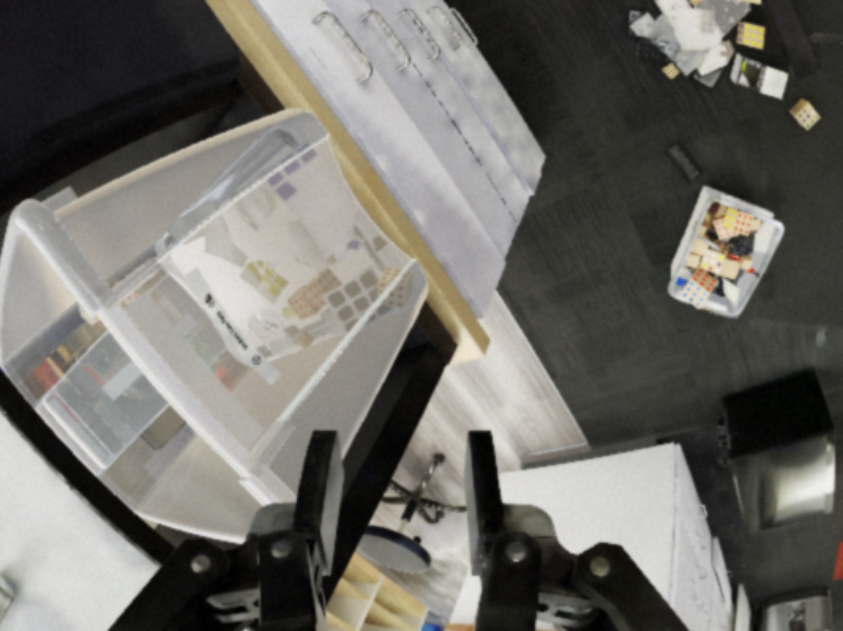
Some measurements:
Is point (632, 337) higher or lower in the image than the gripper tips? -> Higher.
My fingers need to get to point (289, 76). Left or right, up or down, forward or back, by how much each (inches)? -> 5.1 inches left, 4.4 inches up and 16.1 inches forward.
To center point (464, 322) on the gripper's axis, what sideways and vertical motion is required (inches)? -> 2.5 inches right and 6.8 inches down.
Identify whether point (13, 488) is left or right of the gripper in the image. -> Left.
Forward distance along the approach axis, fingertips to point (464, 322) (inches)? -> Approx. 15.1 inches.
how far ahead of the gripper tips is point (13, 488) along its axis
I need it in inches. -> Approx. 0.6 inches.
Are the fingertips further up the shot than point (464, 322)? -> No.
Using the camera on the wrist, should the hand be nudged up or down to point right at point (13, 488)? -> Down.
